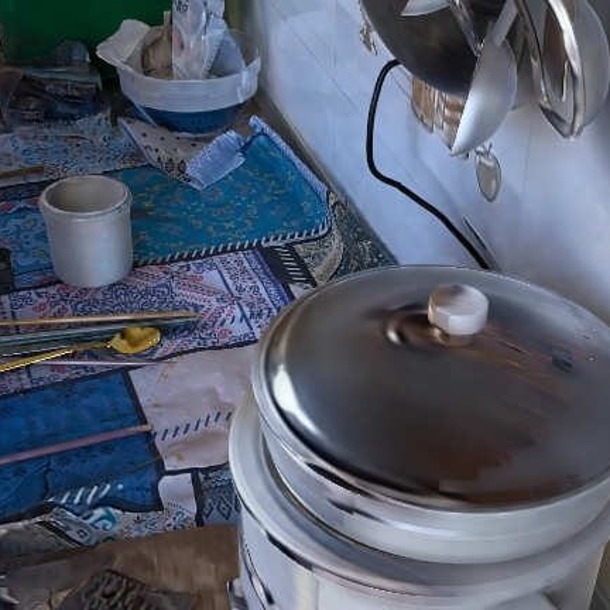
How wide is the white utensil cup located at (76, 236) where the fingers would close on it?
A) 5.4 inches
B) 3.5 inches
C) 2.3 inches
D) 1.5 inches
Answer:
B
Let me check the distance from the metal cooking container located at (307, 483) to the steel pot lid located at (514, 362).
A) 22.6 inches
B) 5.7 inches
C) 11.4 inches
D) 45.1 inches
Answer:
B
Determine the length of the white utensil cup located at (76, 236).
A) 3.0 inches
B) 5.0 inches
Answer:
B
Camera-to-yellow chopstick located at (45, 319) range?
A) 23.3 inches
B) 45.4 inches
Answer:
B
